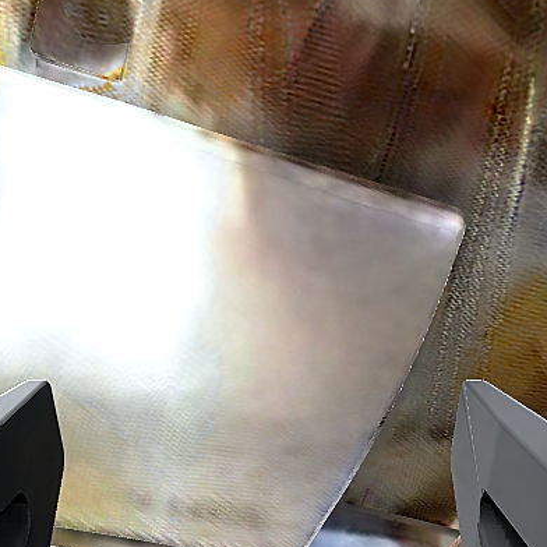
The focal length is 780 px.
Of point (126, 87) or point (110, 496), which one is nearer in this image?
point (126, 87)

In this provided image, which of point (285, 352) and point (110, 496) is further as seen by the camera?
point (110, 496)

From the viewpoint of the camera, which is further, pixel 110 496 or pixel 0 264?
pixel 110 496

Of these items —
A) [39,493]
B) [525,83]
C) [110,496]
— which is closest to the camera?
[39,493]

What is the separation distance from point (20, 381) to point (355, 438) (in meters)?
0.061

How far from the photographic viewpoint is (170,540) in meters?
0.168

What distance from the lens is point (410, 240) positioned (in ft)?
0.416

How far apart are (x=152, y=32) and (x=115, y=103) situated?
0.012 metres

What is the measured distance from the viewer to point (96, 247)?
124mm

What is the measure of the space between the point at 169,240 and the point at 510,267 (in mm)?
62

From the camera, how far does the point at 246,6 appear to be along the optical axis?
112 millimetres

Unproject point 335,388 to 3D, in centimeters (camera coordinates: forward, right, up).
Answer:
(13.8, 1.1, -2.1)

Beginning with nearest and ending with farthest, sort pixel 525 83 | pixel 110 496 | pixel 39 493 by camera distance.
pixel 39 493 < pixel 525 83 < pixel 110 496

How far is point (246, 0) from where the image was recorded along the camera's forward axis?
4.41 inches

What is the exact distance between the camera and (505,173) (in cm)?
12.8

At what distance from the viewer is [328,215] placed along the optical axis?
124mm

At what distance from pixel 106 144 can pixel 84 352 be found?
3.6 cm

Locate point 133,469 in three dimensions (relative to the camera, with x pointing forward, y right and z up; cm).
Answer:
(15.1, -2.8, -3.9)

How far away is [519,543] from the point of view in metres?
0.087

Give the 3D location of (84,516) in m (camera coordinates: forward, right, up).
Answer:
(0.163, -0.040, -0.052)

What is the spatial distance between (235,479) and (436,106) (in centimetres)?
8.0

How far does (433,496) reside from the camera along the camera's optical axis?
0.190 meters

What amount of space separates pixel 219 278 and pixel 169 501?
58mm
